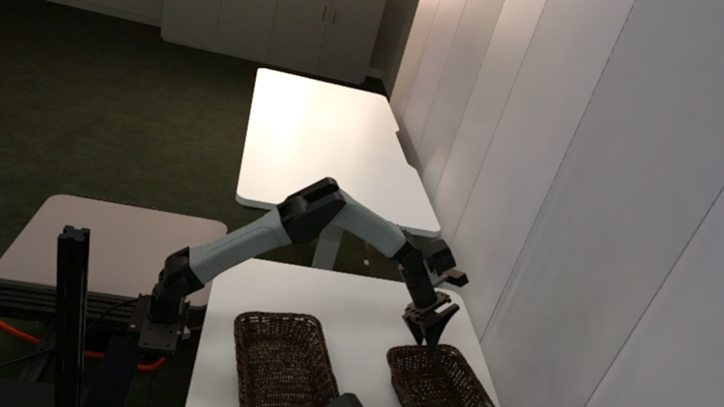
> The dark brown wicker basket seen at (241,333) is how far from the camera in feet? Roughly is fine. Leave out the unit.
4
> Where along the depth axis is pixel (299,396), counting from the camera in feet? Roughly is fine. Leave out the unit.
4
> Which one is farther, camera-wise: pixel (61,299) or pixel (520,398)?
pixel (520,398)
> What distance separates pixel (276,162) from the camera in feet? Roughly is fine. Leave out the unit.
7
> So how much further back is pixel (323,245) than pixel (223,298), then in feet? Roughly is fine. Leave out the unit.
2
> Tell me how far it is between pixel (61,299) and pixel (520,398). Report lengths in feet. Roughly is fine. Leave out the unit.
3
